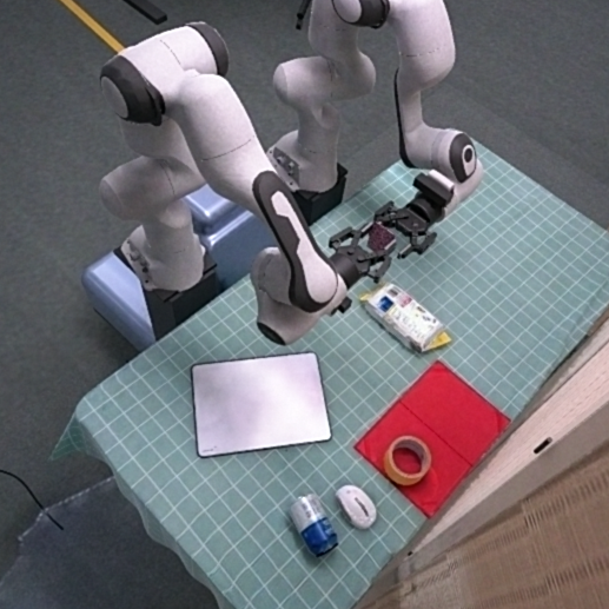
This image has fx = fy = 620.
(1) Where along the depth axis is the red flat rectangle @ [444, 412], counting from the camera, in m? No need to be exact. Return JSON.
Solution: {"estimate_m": 1.5}
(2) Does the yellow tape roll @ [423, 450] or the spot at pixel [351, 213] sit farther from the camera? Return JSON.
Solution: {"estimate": "spot at pixel [351, 213]"}
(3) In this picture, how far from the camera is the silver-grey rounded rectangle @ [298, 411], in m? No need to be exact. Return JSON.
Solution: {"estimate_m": 1.4}
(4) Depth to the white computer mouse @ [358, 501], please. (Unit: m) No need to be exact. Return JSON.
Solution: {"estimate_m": 1.3}
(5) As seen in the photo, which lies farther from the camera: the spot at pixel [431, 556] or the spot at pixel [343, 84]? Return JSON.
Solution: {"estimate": "spot at pixel [343, 84]"}
